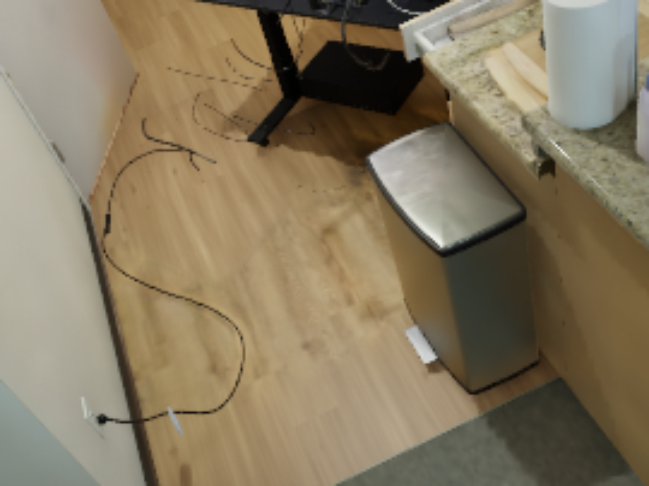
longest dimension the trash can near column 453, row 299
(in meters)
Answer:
About 0.77 m.
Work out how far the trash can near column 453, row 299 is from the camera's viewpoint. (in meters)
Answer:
About 1.98 m.
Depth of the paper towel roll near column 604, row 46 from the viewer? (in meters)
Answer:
About 1.41 m.
